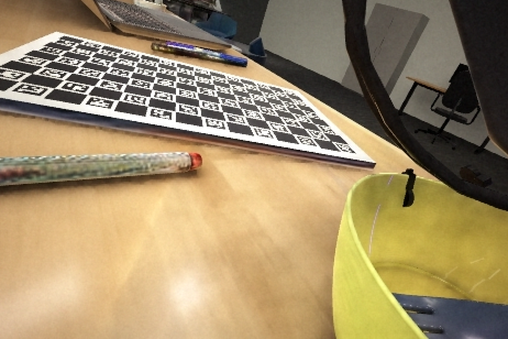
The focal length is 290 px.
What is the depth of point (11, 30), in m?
0.31
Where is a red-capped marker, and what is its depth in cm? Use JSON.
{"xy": [110, 166], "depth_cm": 14.1}
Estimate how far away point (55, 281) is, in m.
0.10
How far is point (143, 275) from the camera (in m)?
0.11
